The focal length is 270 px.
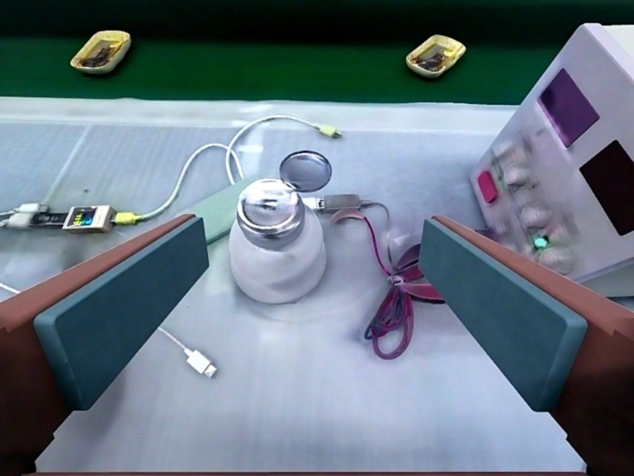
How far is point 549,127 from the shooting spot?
20.1cm

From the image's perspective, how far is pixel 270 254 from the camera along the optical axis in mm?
195

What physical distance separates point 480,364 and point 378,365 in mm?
83

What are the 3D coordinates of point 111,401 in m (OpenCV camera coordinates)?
(-0.158, 0.125, 0.211)

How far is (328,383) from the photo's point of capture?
21.7 cm

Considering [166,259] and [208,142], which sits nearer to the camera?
[166,259]

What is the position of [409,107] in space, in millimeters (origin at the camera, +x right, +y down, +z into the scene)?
(121, -171, 361)

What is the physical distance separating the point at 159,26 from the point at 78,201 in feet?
1.229

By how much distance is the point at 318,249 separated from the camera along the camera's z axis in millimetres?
215

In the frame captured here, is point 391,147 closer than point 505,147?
No

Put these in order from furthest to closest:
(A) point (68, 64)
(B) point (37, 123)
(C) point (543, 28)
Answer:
(C) point (543, 28) > (A) point (68, 64) > (B) point (37, 123)

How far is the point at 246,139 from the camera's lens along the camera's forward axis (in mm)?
337

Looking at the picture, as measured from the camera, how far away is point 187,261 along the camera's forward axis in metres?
0.085

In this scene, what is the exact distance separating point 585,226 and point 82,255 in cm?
41.1

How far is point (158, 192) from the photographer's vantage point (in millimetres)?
300

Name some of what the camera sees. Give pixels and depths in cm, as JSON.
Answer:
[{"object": "cream open casing", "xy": [442, 55], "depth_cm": 40.5}, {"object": "white rounded bottle", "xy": [274, 268], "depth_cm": 19.9}, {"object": "small electronic display", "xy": [91, 224], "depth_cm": 26.8}, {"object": "usb connector", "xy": [327, 205], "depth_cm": 28.1}, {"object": "white cable plug", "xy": [197, 358], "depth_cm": 21.9}, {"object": "white usb cable", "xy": [131, 217], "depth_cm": 27.5}]

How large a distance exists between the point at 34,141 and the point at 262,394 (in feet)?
1.327

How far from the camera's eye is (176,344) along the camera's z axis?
0.230 meters
